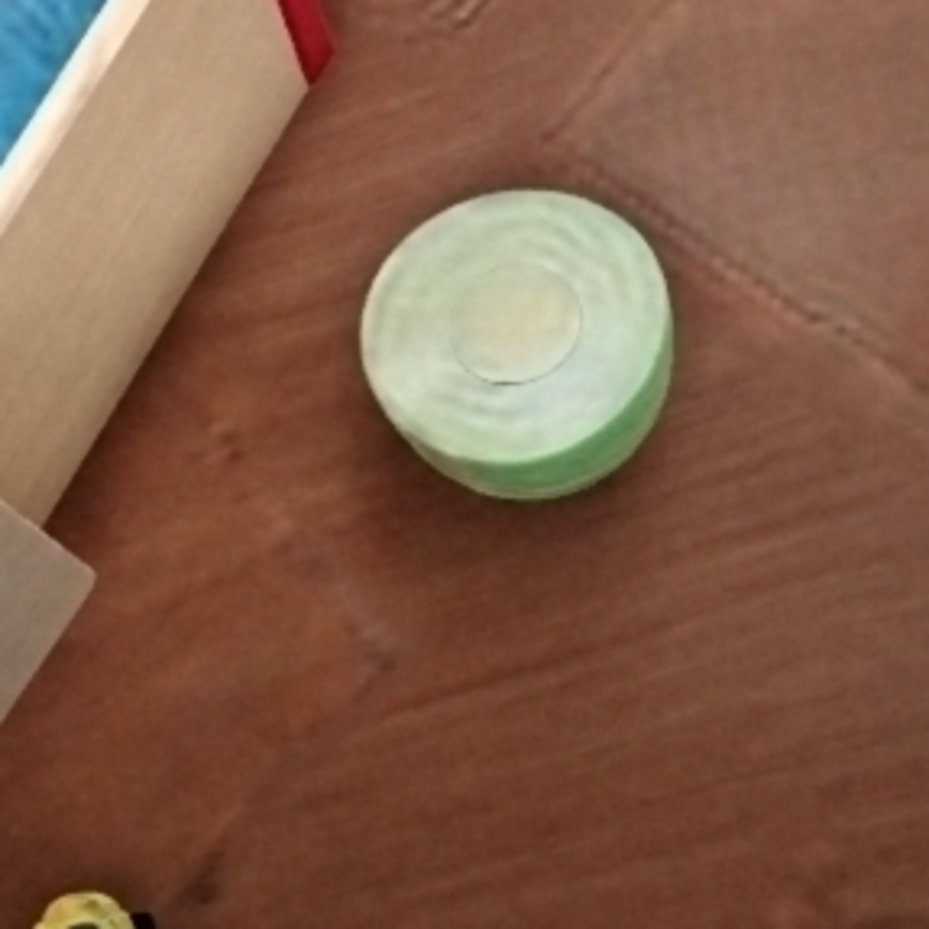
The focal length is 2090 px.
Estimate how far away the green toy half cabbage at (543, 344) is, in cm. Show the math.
Physical size: about 5.1 cm
Edge pixels: (360, 344), (672, 344)
Size in the image = 672 - 360 = 312 px
Distance from the camera = focal length * physical size / size in the image = 2090 * 5.1 / 312 = 34.2 cm
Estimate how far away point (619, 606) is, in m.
0.36
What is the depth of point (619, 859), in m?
0.34
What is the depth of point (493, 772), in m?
0.35
